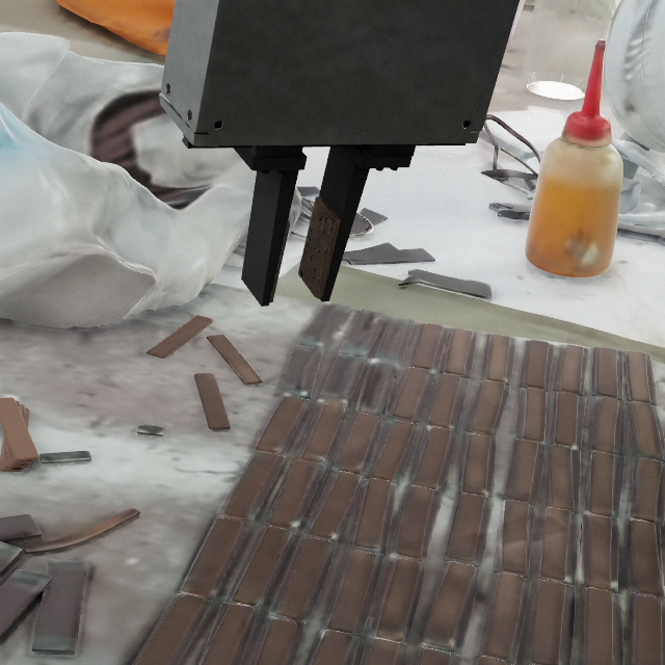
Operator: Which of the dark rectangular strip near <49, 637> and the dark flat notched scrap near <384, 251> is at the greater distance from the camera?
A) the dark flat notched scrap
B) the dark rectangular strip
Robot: A)
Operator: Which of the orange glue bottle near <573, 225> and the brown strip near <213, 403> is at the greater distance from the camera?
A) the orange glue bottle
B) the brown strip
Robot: A)
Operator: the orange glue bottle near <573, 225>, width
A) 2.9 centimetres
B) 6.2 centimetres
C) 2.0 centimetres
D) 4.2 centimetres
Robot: B)
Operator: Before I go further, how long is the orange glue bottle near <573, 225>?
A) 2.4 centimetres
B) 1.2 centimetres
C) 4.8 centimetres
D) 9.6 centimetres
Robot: D)
